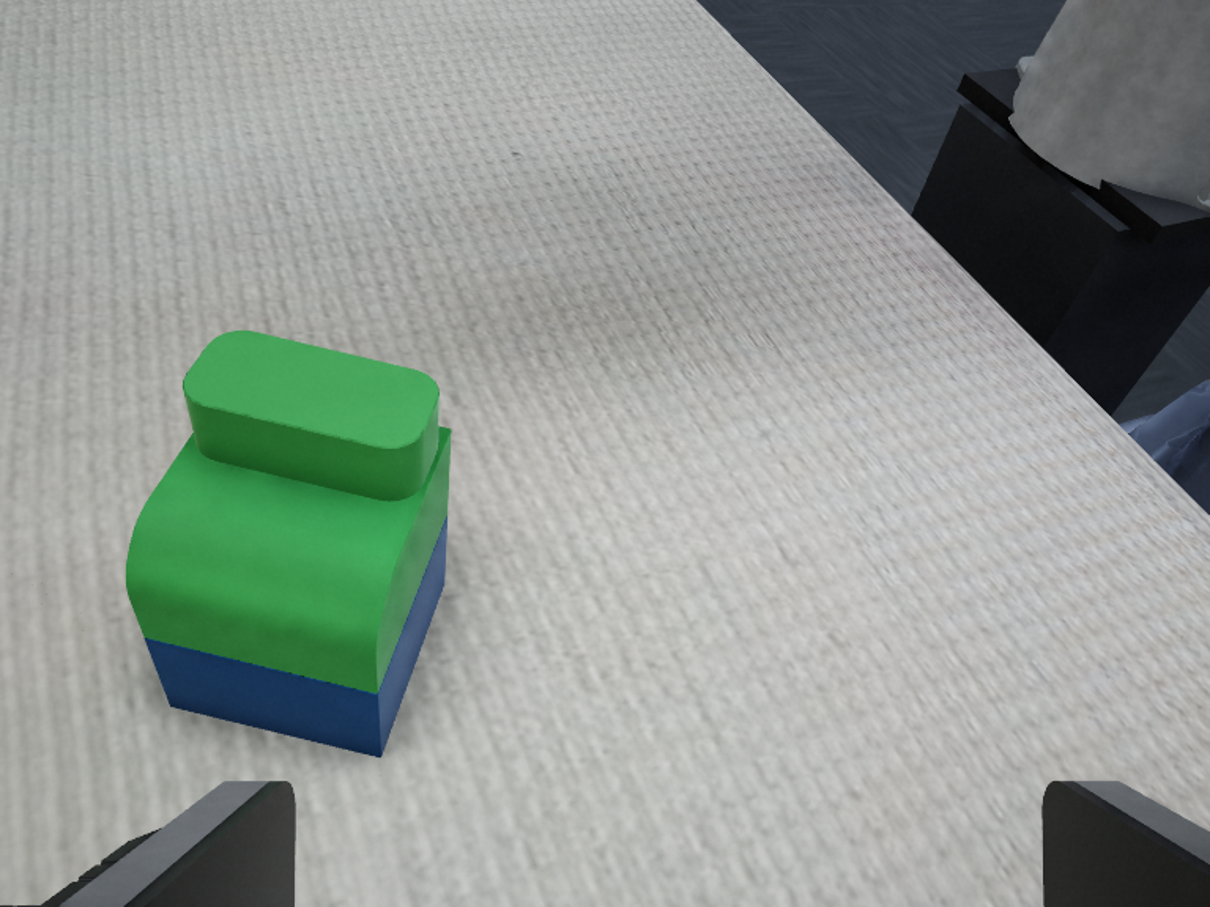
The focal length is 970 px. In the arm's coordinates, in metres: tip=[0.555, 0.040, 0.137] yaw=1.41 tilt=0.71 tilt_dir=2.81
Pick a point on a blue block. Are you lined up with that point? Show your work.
Blue block: at (287, 712)
Spot straight below the gripper: below the image
Gap right in the image ≈ -0.075 m
Gap up in the image ≈ 0.084 m
Image right, in the arm's axes = (cos(yaw), sin(yaw)) = (cos(1.41), sin(1.41)) = (0.160, 0.987)
Image up, in the arm's axes = (-sin(yaw), cos(yaw)) = (-0.987, 0.160)
Move = gap right · image right + gap up · image up = -0.075 · (0.160, 0.987) + 0.084 · (-0.987, 0.160) = (-0.095, -0.061) m
Goal = tip + move = (0.555, 0.040) + (-0.095, -0.061) = (0.460, -0.021) m
Distance to move = √((-0.095)² + (-0.061)²) = 0.113 m
Lined up (within 0.02 m)? 0.113 ≥ 0.02, so no
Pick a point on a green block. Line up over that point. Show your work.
Green block: at (244, 572)
Spot straight below the gripper: below the image
Gap right in the image ≈ -0.082 m
Gap up in the image ≈ 0.092 m
Image right, in the arm's axes = (cos(yaw), sin(yaw)) = (cos(1.41), sin(1.41)) = (0.160, 0.987)
Image up, in the arm's axes = (-sin(yaw), cos(yaw)) = (-0.987, 0.160)
Move = gap right · image right + gap up · image up = -0.082 · (0.160, 0.987) + 0.092 · (-0.987, 0.160) = (-0.104, -0.066) m
Goal = tip + move = (0.555, 0.040) + (-0.104, -0.066) = (0.451, -0.026) m
Distance to move = √((-0.104)² + (-0.066)²) = 0.123 m
Lined up already (within 0.02 m)? 0.123 ≥ 0.02, so no
